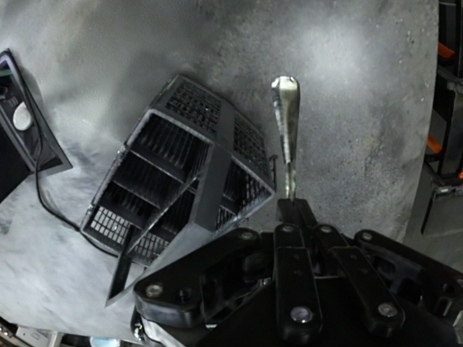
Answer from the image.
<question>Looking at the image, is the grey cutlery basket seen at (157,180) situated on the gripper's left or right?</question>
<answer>Left</answer>
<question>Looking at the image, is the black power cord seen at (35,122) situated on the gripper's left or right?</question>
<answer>Left</answer>
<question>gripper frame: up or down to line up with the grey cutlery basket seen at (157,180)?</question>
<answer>Down</answer>
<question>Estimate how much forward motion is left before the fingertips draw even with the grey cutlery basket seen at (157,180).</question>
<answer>0.165 metres</answer>
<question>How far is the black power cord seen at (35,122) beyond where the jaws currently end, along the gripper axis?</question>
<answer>0.203 metres</answer>
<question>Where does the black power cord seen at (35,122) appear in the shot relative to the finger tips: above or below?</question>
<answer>Above</answer>
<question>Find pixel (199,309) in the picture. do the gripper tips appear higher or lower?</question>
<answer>Higher</answer>
